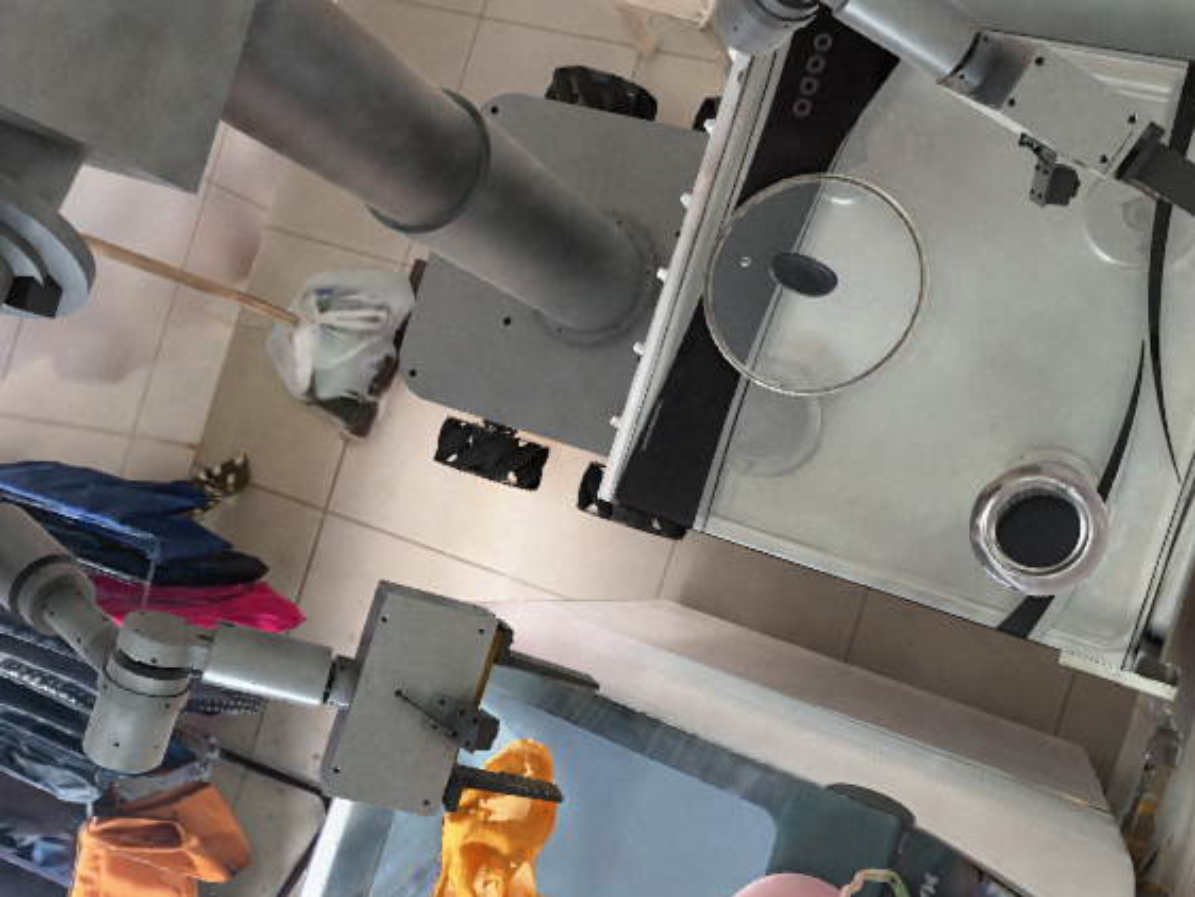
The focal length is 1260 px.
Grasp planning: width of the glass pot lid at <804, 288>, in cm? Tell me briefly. I'd put it at 20.0 centimetres.
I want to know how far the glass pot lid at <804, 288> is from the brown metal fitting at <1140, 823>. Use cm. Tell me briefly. Somewhere around 56.2 centimetres.
